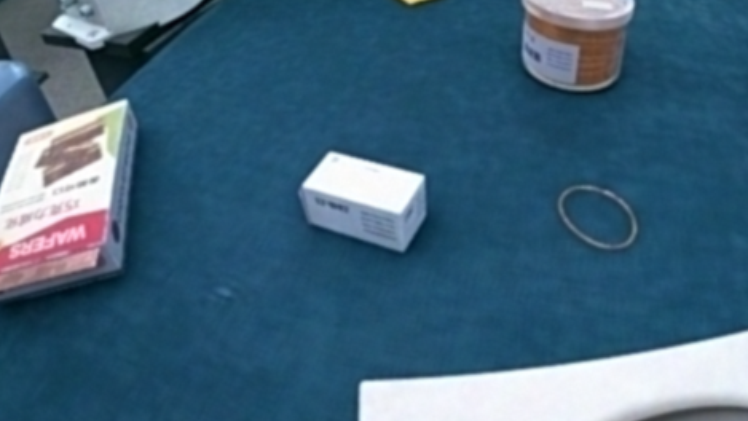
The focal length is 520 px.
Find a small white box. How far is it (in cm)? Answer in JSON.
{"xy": [364, 201], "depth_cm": 26.1}
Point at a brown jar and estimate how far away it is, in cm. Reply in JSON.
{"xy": [602, 50], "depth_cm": 33.1}
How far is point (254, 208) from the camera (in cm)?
31.4
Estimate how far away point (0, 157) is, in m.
0.48
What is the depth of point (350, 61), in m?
0.43
